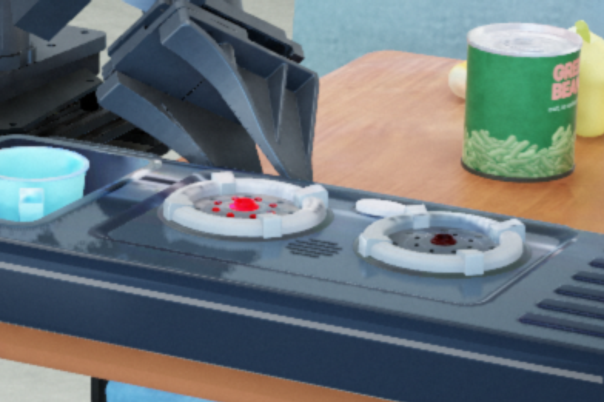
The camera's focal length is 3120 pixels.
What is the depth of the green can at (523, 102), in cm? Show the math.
Real span ≈ 6.6 cm
Opposite edges: (465, 100), (577, 105)
Span in the image = √((577 - 465)² + (105 - 100)²) = 112 px
Depth = focal length × real span / span in the image = 3120 × 6.6 / 112 = 183.9 cm
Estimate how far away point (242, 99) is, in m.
1.705
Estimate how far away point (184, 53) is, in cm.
170.0
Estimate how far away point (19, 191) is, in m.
1.650
